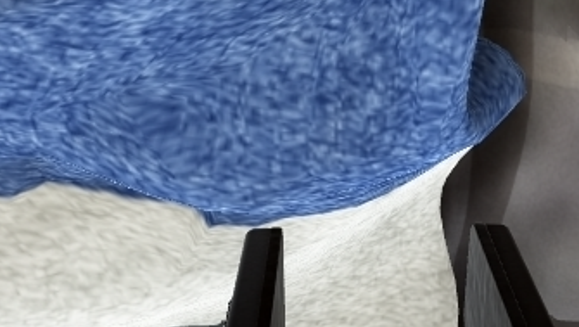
So how far away from us is the spot at 426,234 in this picture? Roughly is fine.
17 centimetres
From this vantage point, how far off is the spot at 189,205? Roughly is fine.
15 centimetres
Depth of the spot at 35,163 from the viewer? Roughly is fine.
15 centimetres
Camera-to-spot at 284,218 range? Roughly is fine.
16 centimetres
How far is the spot at 419,243 from the spot at 154,18? Roughly is fine.
8 centimetres
I'd like the distance from the camera to the spot at 154,18. Roughly is fine.
14 centimetres
Tell me: the spot at 341,96 or the spot at 419,243, which is nearer the camera?
the spot at 341,96
I need the actual distance from the spot at 284,218 to the spot at 341,96, not the on-screen one. Roughly is fine.
3 centimetres
